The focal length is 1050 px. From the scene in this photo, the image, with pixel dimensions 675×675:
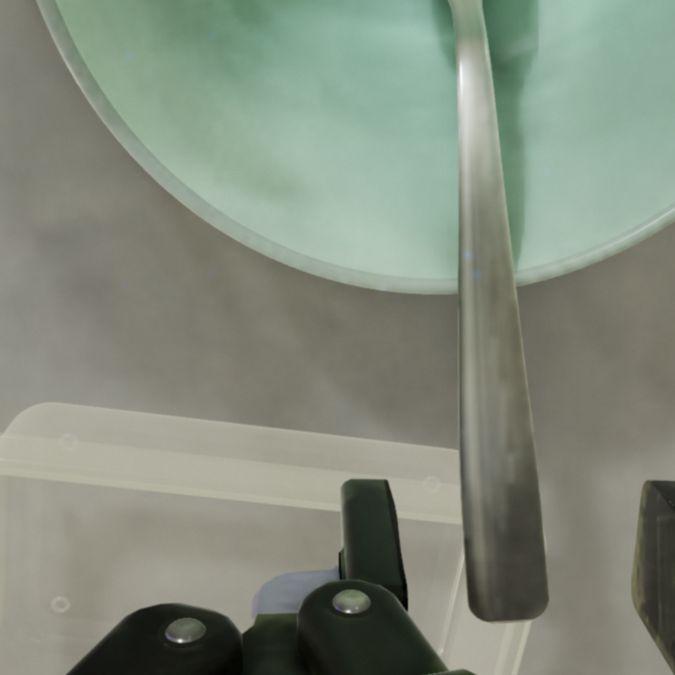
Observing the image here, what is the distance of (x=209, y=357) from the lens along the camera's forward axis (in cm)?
29.1

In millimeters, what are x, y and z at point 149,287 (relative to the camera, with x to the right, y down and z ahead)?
(-50, -13, 283)

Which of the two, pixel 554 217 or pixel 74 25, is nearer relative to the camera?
pixel 74 25

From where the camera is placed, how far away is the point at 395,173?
23.7 cm

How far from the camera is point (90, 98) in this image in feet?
0.62

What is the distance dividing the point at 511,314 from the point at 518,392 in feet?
0.05

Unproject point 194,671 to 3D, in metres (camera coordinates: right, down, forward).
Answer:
(-0.014, 0.034, 0.106)

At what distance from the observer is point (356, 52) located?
0.25 m

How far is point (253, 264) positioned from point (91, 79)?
0.10 metres

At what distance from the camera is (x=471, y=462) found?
0.664 feet

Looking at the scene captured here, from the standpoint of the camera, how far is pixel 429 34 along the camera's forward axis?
249mm

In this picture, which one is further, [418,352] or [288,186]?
[418,352]

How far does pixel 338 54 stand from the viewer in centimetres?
24.7

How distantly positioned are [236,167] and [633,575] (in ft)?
0.37

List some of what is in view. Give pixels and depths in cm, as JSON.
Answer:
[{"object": "utensil", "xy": [502, 472], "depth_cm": 20.2}]

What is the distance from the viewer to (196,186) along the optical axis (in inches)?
7.86

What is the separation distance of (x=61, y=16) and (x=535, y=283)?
0.15 meters

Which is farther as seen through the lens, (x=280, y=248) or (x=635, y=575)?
(x=280, y=248)
